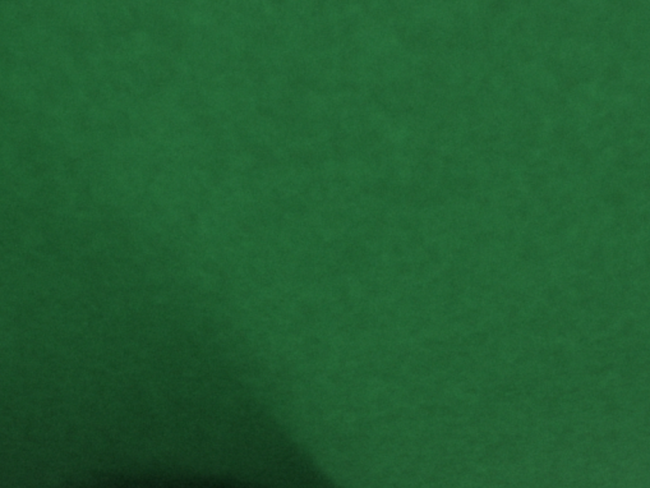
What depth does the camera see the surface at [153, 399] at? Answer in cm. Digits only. 9
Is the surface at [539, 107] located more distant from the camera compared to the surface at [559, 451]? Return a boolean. false
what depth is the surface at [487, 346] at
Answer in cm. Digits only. 9
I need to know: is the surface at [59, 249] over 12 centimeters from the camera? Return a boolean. false
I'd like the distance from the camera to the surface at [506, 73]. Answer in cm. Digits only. 7
